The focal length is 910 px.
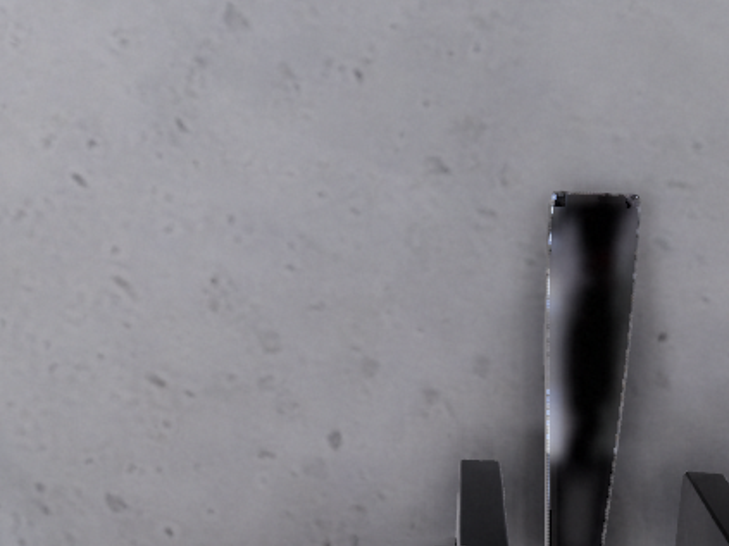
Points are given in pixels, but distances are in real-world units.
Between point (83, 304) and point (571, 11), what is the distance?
102 millimetres

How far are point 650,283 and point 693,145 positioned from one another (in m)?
0.03

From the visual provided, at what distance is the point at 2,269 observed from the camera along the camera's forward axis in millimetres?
172

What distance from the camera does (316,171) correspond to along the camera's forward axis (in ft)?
0.54

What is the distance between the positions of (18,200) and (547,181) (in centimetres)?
9.6

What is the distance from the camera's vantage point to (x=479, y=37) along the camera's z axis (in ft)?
0.51

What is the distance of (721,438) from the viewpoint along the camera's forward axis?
16.5 centimetres

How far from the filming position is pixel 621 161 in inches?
6.21

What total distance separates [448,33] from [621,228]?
4.6cm

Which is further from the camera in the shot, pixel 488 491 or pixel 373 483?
pixel 373 483

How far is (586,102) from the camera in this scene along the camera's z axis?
157mm

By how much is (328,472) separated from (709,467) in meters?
0.07

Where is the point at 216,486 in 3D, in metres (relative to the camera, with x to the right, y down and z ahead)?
(-0.028, 0.041, 0.175)

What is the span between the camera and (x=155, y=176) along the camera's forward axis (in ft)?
0.54

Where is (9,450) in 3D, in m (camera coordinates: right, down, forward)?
(-0.067, 0.034, 0.178)

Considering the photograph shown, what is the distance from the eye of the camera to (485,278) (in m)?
0.16

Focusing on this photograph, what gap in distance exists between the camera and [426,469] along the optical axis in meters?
0.17

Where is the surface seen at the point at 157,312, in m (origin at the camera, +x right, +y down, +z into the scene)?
(-0.038, 0.007, 0.170)

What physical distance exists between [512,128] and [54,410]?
0.329 feet
